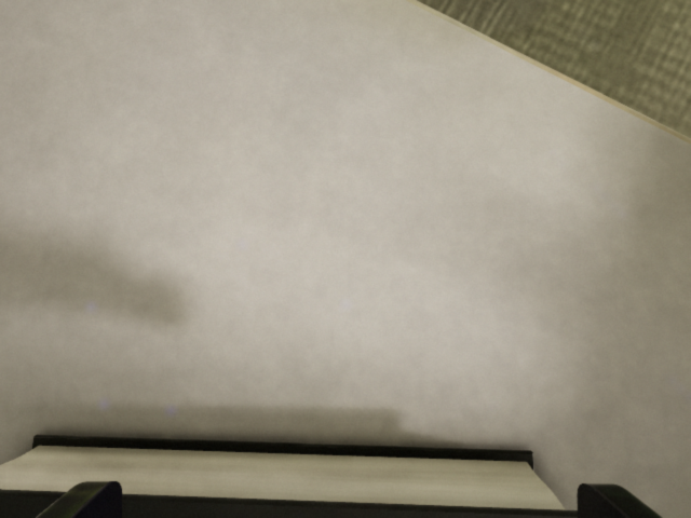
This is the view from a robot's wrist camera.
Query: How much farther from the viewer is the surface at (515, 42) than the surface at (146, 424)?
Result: Approximately 500 millimetres
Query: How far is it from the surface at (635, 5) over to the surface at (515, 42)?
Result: Approximately 253 millimetres
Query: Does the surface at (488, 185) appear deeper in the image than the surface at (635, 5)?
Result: No
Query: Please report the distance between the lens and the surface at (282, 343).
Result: Approximately 166 millimetres
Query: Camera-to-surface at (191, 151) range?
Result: Approximately 183 millimetres
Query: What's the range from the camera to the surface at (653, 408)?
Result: Approximately 154 millimetres
